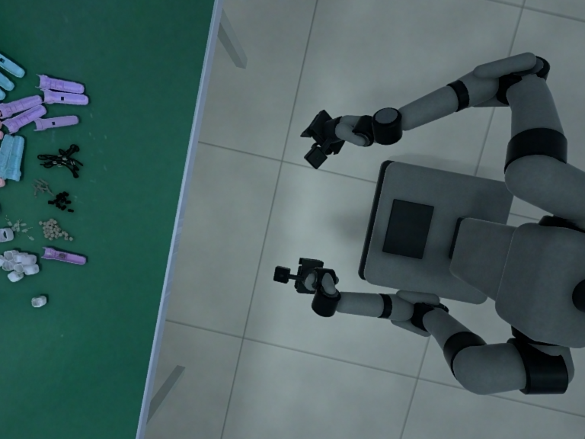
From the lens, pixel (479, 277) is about 76 centimeters away.
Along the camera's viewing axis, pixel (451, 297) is 122 centimeters out.
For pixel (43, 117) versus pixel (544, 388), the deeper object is pixel (43, 117).
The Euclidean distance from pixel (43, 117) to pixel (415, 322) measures 96 centimeters.
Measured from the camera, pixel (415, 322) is 85 centimeters away.
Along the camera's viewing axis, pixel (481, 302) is 121 centimeters out.
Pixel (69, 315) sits 72 centimeters from the camera.
